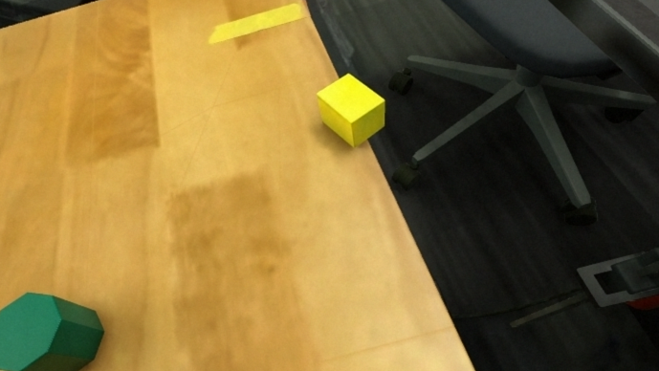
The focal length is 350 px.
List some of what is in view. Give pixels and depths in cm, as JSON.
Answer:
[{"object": "green block", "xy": [48, 331], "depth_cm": 14.8}, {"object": "yellow tape", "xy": [293, 10], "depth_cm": 33.5}, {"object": "yellow block", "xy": [351, 115], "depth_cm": 22.6}]

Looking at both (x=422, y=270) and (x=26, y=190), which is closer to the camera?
(x=422, y=270)

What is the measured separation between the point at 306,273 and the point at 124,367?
115 mm

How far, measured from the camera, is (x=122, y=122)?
269 mm

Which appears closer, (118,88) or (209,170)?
(209,170)

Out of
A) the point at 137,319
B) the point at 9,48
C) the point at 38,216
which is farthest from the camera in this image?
the point at 9,48

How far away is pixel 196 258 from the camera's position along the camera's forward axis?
8.18 inches

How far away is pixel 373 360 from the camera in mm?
179

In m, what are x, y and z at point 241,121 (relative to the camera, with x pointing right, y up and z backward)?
(-0.069, 0.048, -0.266)

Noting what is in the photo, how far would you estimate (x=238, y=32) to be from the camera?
1.054 feet

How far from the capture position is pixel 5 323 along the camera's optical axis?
14.9cm

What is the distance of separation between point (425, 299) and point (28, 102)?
0.361 meters

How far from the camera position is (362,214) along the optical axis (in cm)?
22.3

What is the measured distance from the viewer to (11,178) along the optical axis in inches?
9.54

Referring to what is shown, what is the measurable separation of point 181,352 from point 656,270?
23.9cm

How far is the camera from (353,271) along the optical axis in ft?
0.670

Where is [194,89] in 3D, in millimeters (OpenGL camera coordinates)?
(-115, 80, -286)

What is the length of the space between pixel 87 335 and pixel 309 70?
9.51 inches
